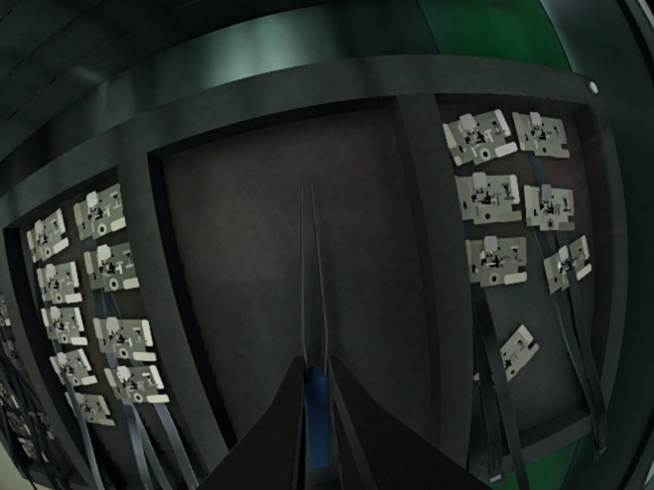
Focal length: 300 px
Question: How far away from the fingertips is the circuit board seen at [489, 193]?
Answer: 103 mm

